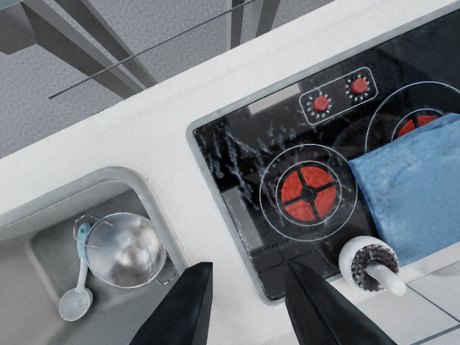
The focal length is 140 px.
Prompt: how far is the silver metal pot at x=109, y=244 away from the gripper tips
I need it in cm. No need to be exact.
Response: About 21 cm.

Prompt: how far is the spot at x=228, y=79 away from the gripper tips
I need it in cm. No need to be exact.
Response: About 15 cm.

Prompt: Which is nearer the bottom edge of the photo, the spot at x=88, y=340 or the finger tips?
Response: The spot at x=88, y=340.

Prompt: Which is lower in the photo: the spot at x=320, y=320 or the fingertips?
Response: The spot at x=320, y=320.

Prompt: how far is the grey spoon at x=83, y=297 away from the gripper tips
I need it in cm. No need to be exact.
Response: About 29 cm.

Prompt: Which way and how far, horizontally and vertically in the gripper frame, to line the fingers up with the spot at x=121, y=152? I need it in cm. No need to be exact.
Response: 11 cm to the left / 7 cm up.

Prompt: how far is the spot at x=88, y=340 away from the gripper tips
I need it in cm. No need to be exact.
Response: About 25 cm.

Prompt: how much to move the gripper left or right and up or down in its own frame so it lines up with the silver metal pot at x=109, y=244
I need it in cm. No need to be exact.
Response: 17 cm to the left / 5 cm down.

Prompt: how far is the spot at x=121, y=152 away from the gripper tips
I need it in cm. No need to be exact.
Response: About 15 cm.

